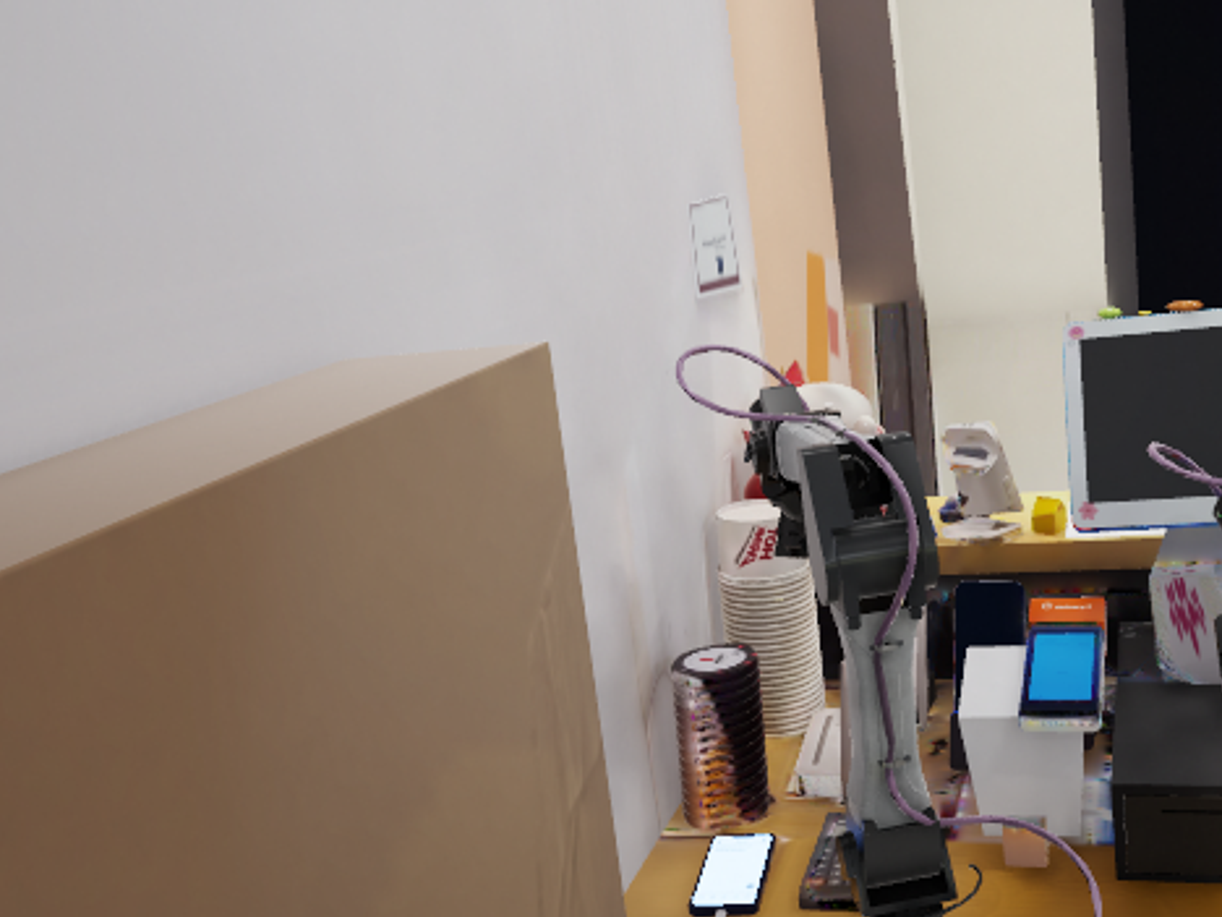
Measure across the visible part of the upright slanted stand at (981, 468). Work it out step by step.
Actual span ≈ 15.7 cm
Edge pixels: (980, 423), (983, 545)
Span in the image = √((983 − 980)² + (545 − 423)²) = 122 px
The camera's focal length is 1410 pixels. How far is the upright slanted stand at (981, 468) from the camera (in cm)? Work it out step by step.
Distance from the camera = focal length × actual span ÷ span in the image = 1410 × 15.7 ÷ 122 = 181.5 cm
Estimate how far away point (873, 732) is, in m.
1.135
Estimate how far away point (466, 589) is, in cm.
80.5
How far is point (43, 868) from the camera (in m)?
0.499
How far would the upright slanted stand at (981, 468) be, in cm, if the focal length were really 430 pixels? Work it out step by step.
Distance from the camera = focal length × actual span ÷ span in the image = 430 × 15.7 ÷ 122 = 55.3 cm
